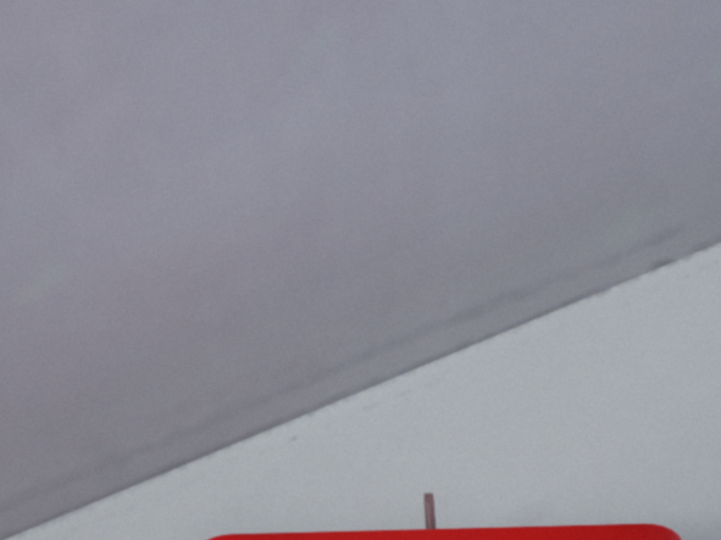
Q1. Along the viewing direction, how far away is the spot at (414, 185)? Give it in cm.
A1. 21.5 cm.

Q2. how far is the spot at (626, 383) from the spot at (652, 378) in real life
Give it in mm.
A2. 6 mm.

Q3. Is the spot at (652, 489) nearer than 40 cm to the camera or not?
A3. Yes.

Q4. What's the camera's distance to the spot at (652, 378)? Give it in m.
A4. 0.220 m.

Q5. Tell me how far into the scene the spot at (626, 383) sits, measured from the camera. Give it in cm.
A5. 21.9 cm.

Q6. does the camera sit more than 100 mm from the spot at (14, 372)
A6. Yes.

